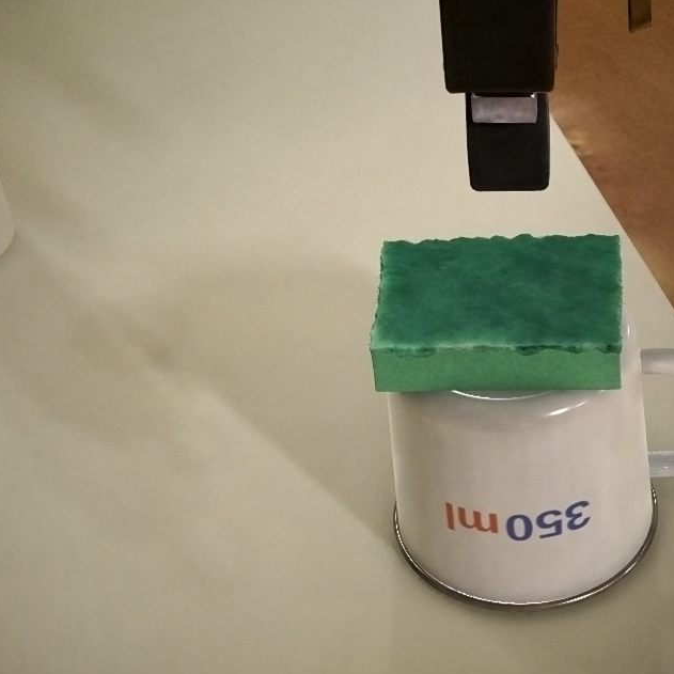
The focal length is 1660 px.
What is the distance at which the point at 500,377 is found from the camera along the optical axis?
0.536 m

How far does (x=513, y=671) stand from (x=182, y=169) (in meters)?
0.365

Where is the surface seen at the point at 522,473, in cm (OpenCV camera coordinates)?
(6.1, 4.5, 54.4)

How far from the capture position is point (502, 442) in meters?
0.537

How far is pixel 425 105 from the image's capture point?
0.853 metres

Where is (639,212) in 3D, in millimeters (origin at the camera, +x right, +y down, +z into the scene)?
(374, -155, 2048)

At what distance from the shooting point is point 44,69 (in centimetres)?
93.6

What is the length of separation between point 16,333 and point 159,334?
0.068 meters

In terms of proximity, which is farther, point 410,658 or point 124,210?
point 124,210

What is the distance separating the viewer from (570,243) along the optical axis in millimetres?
566

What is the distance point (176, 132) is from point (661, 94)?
1.495m

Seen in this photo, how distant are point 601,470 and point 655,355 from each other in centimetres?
4.4

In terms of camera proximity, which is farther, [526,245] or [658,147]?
[658,147]

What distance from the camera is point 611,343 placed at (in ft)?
1.713

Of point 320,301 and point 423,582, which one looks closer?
point 423,582

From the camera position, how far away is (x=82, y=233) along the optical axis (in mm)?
803

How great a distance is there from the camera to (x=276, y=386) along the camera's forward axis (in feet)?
2.281

